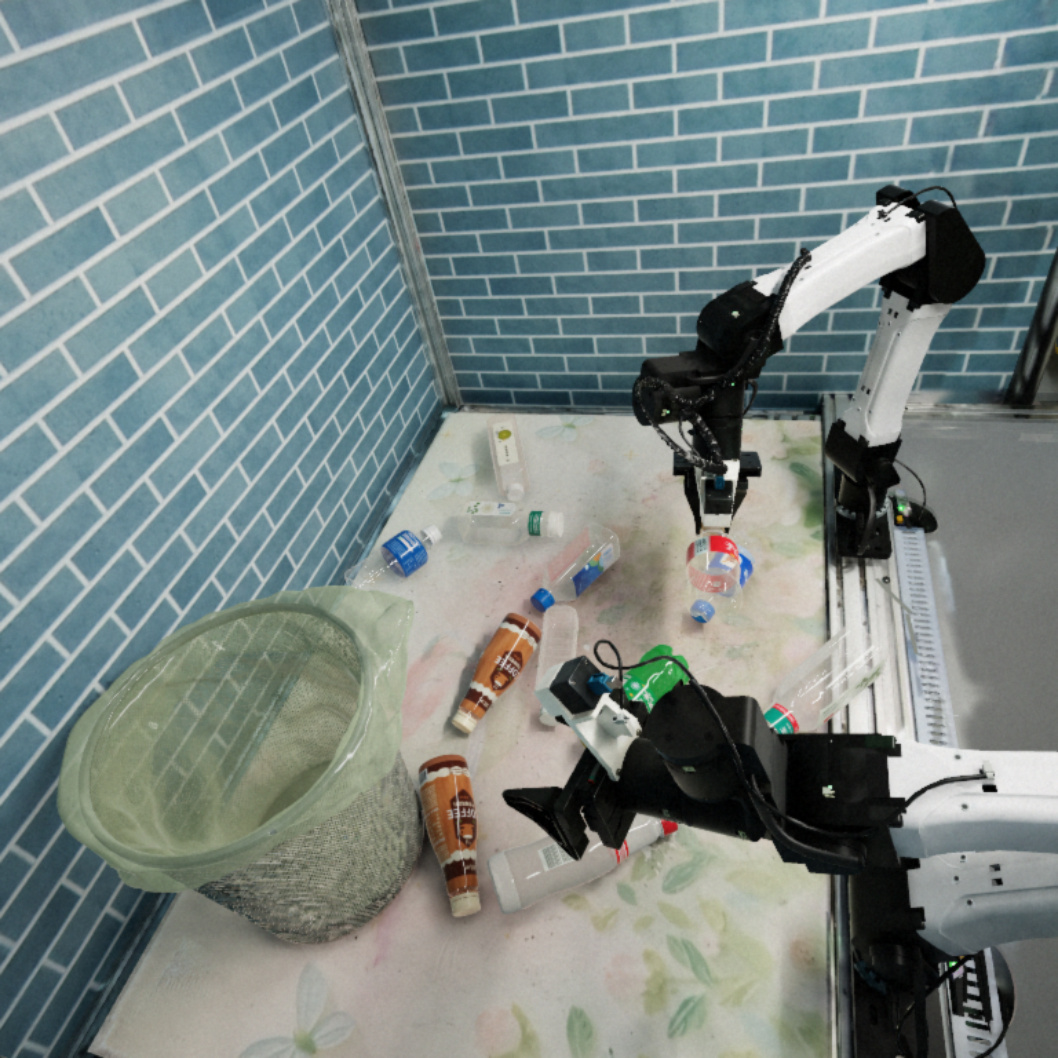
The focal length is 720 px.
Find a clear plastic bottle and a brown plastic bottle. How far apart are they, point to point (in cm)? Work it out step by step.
Clear plastic bottle: pixel (707, 587), depth ≈ 77.6 cm
Brown plastic bottle: pixel (444, 814), depth ≈ 78.9 cm
Gap across the image ≈ 37.7 cm
Depth gap = 78.9 - 77.6 = 1.3 cm
Straight-line distance = √(gap across the image² + depth gap²) = √(37.7² + 1.3²) = 37.7 cm
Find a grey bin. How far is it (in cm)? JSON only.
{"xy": [223, 887], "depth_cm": 61.9}
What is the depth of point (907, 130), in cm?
99.2
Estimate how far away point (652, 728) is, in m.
0.488
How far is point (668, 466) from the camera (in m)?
1.235
